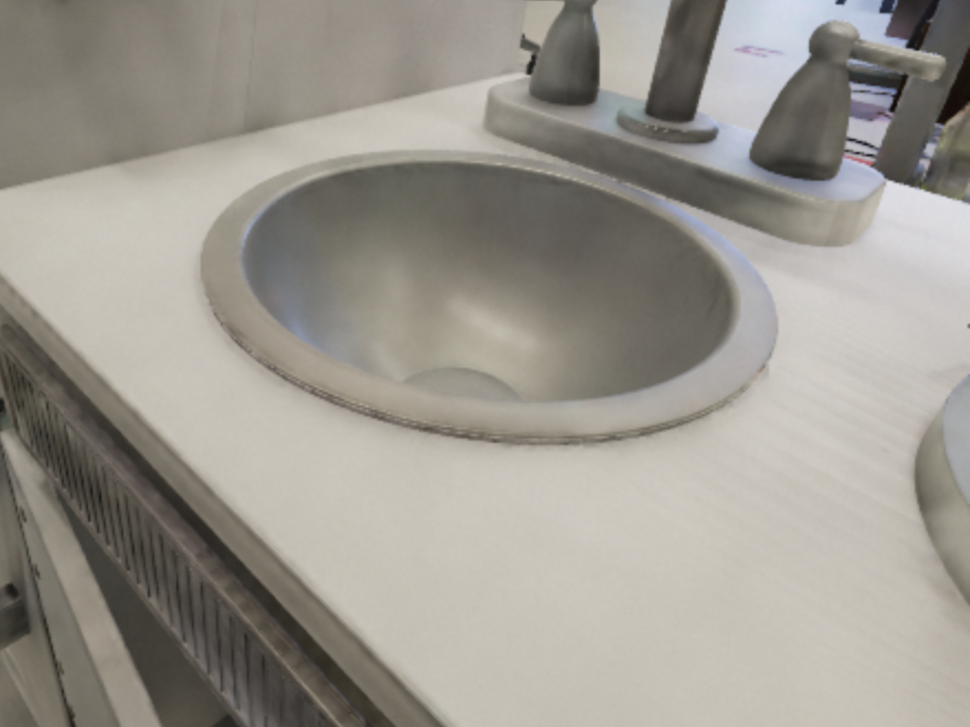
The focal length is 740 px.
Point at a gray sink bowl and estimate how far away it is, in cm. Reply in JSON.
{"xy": [532, 355], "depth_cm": 27.6}
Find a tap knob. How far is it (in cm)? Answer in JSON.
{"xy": [818, 84], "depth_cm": 24.9}
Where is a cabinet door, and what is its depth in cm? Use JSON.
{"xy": [69, 602], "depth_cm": 21.7}
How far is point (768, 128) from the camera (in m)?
0.26
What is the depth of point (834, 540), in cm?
13.8
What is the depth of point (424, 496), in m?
0.14
